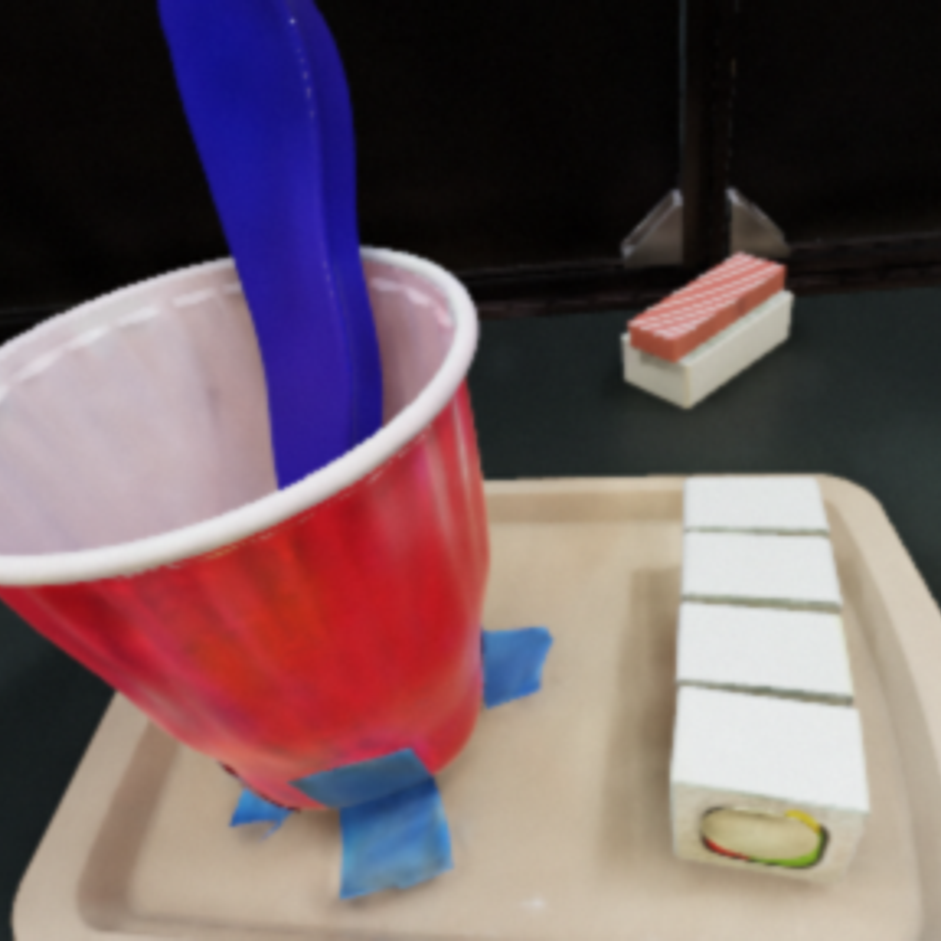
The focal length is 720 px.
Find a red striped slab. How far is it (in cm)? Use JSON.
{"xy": [668, 331], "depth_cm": 27.7}
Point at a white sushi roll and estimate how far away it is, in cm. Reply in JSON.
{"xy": [766, 504], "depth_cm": 19.2}
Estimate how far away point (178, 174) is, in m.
0.35
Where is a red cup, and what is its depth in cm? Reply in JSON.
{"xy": [37, 459], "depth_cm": 14.5}
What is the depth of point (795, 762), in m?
0.14
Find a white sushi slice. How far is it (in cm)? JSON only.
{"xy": [795, 586], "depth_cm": 17.0}
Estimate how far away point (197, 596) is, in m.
0.10
